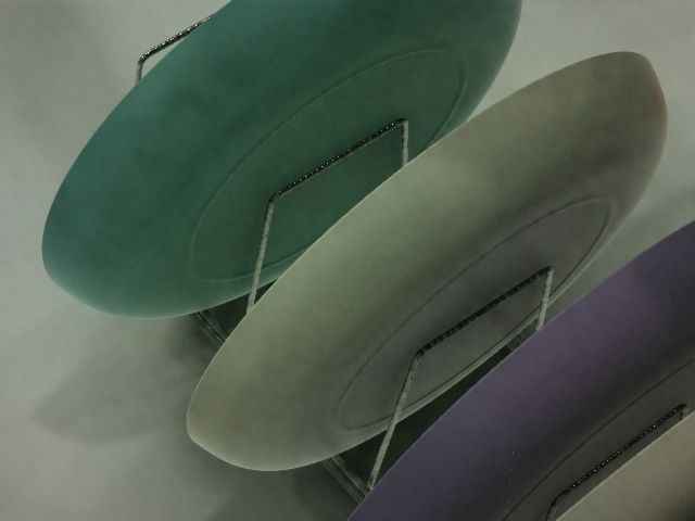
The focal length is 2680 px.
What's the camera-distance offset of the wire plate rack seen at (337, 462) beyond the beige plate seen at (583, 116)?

approximately 13.0 cm

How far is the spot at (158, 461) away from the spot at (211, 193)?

approximately 14.1 cm

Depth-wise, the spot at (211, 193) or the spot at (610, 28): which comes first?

the spot at (211, 193)

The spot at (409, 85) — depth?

approximately 91.2 cm

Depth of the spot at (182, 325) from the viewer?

approximately 100.7 cm

